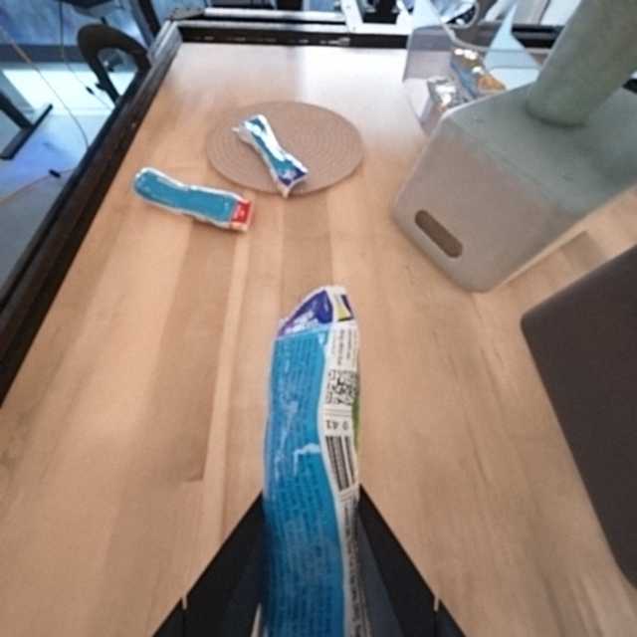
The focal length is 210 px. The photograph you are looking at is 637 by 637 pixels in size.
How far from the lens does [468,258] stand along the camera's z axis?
0.176 metres

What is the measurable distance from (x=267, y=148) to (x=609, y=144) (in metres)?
0.274

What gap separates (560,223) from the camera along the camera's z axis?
0.422 ft

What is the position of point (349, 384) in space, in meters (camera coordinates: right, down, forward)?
(0.011, 0.023, 0.072)

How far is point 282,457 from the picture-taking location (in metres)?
0.063

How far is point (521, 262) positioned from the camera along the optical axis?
0.157 meters

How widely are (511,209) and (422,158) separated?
3.24 inches

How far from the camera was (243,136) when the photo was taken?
0.250 m

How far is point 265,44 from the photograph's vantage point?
1.251 ft

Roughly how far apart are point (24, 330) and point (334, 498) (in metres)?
0.255

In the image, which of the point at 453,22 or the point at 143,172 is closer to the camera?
the point at 143,172

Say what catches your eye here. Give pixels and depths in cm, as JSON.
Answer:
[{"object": "light gray plastic bin", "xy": [576, 173], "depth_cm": 13.0}, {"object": "blue granola bar", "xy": [302, 372], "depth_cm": 7.2}]

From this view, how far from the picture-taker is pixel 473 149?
14.3cm

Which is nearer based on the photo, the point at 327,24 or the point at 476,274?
the point at 476,274

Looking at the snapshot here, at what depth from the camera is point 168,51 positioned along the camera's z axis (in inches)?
13.66

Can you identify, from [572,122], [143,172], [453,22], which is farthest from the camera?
[453,22]

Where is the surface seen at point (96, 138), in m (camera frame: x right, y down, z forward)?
(-0.247, -0.200, 0.232)

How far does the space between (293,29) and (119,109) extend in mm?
339
